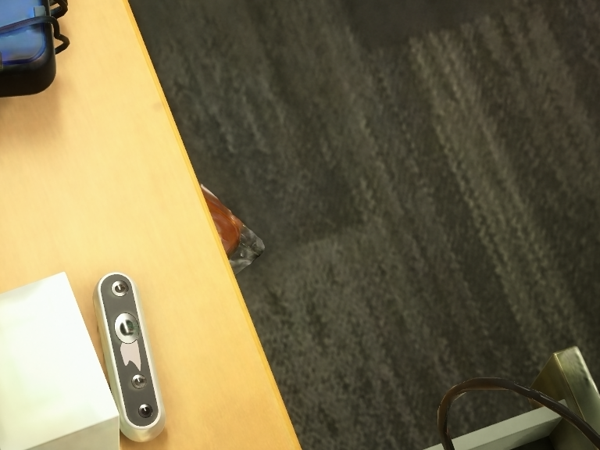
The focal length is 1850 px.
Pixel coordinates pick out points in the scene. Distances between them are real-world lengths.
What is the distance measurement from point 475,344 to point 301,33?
414 millimetres

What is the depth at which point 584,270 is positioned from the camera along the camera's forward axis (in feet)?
6.681

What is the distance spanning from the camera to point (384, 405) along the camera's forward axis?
1.958 metres

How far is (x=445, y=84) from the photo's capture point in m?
2.107

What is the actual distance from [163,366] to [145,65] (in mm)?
173

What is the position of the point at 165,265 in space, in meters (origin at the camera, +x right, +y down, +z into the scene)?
(-0.071, 0.021, 0.973)

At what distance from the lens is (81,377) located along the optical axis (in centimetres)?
81.7

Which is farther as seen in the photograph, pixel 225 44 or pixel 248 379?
pixel 225 44

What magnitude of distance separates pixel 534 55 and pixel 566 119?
8.7cm

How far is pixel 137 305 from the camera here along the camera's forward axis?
936 millimetres

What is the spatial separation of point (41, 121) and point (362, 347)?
102.2 centimetres

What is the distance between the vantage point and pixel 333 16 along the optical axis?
6.980 ft

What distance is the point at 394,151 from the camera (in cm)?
207.0

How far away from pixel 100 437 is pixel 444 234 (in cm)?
123.4

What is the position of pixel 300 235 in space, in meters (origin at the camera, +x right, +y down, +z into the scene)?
(0.000, 0.012, 2.022)

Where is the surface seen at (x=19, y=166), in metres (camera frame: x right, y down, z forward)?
(-0.150, -0.031, 0.987)

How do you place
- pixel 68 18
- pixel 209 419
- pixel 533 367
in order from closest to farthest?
1. pixel 209 419
2. pixel 68 18
3. pixel 533 367

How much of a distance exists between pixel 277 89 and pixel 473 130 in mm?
226

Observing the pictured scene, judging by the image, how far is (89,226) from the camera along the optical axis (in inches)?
38.48

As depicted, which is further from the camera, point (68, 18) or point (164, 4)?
point (164, 4)

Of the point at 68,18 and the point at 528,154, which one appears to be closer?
the point at 68,18

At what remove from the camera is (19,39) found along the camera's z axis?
0.955 metres

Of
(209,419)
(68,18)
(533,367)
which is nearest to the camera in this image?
(209,419)
